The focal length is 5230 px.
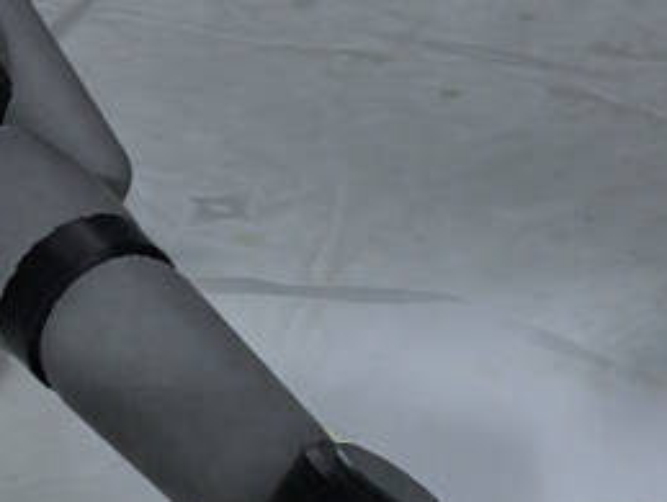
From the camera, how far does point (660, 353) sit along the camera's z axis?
7.785ft

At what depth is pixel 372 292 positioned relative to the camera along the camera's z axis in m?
2.435

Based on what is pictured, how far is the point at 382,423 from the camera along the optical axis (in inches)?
91.85

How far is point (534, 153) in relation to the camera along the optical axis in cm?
254.4

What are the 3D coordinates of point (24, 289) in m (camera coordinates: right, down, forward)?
(-0.109, 0.014, 1.842)

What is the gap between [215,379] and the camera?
1.789 metres

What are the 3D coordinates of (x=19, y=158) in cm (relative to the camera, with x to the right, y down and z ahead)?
(-11.3, -3.3, 187.6)

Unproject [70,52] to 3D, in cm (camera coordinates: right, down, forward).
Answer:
(-13.4, -10.1, 266.1)

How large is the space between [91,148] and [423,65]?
0.754 metres

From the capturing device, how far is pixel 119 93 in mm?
2619

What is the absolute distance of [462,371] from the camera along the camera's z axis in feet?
7.768

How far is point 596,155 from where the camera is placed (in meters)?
2.538

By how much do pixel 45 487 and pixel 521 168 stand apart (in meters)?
0.348

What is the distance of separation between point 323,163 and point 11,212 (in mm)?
699

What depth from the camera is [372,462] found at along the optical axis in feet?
5.771
